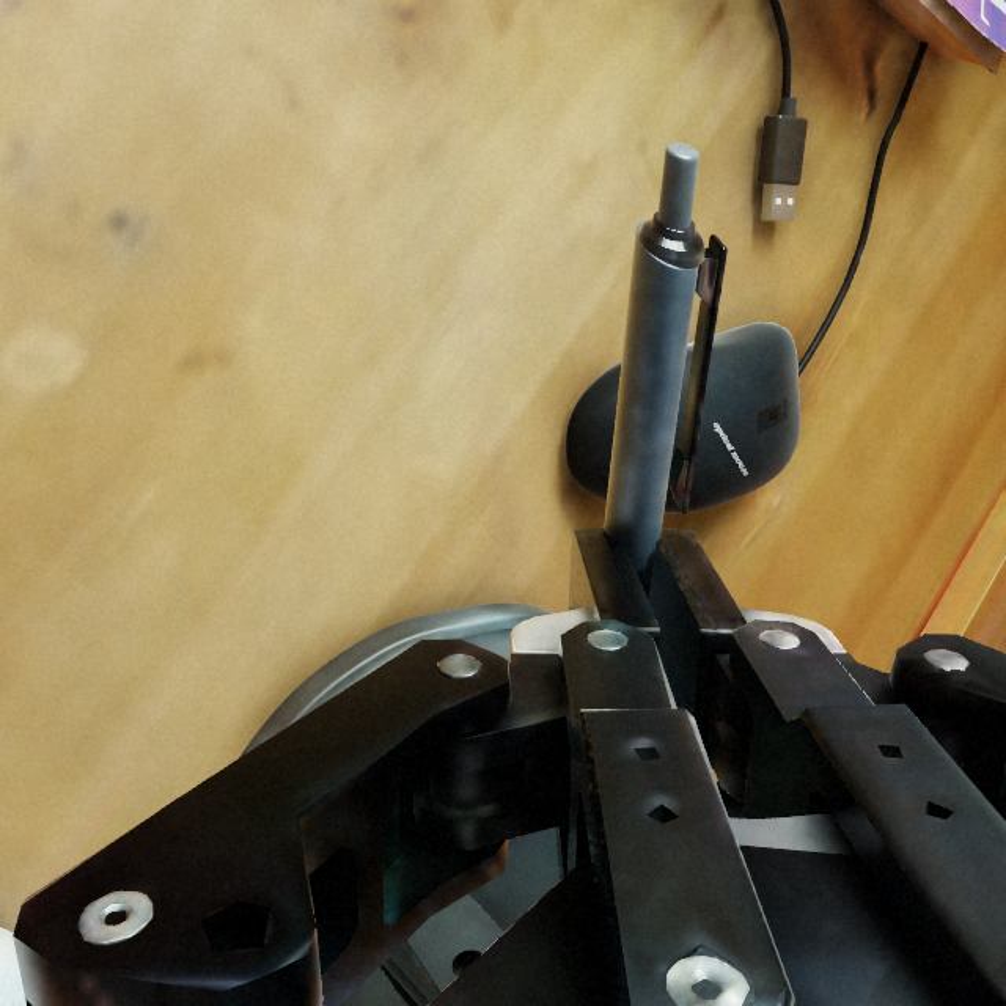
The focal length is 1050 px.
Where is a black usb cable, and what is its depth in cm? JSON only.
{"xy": [785, 181], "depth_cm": 35.4}
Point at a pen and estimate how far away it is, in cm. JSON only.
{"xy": [643, 379], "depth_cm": 14.5}
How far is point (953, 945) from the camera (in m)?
0.077
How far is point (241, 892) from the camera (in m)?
0.085
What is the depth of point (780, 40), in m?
0.345
